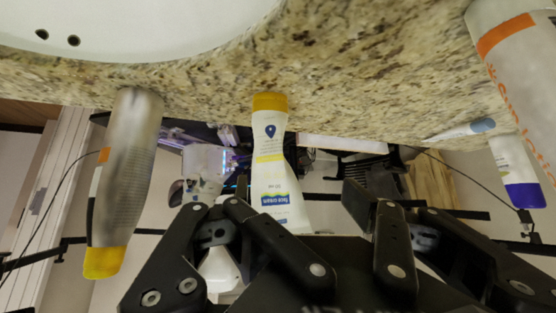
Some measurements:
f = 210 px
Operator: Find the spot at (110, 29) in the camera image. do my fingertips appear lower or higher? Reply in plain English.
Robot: In the camera image, the fingertips appear lower than the spot at (110, 29).
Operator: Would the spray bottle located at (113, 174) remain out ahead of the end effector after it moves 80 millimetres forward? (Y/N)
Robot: N.
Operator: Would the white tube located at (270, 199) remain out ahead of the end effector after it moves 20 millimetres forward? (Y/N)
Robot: Y.
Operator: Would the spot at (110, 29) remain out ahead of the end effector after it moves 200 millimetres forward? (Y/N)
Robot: N.
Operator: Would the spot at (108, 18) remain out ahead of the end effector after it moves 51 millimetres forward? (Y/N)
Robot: Y.
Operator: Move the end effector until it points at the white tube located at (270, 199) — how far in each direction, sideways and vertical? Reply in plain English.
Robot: 14 millimetres to the left and 39 millimetres down.
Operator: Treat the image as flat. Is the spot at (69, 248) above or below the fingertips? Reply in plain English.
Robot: In the image, the spot at (69, 248) is below the fingertips.
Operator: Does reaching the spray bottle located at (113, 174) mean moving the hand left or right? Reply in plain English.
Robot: For the spray bottle located at (113, 174), it's left.
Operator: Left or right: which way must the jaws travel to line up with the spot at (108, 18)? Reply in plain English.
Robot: Left!
